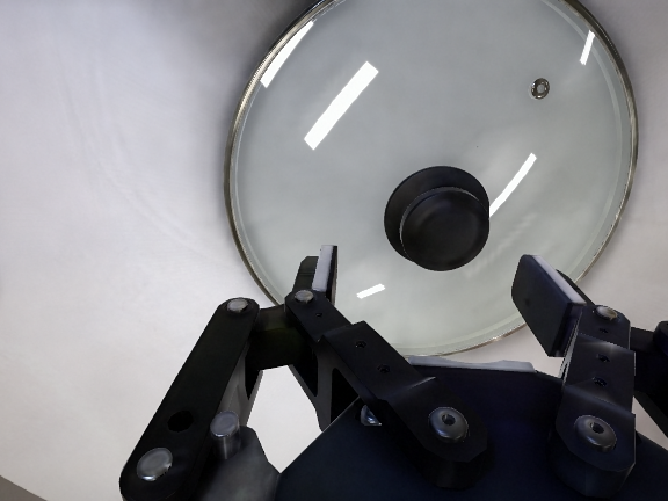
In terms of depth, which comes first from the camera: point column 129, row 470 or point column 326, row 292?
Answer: Point column 129, row 470
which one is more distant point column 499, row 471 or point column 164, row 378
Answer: Point column 164, row 378
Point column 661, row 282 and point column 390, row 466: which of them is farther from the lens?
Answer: Point column 661, row 282
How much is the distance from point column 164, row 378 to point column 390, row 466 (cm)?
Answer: About 29.6 cm
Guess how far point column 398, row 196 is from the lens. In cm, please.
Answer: About 20.9 cm
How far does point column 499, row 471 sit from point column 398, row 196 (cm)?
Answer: About 15.6 cm
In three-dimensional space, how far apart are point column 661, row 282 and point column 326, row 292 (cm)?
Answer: About 28.5 cm
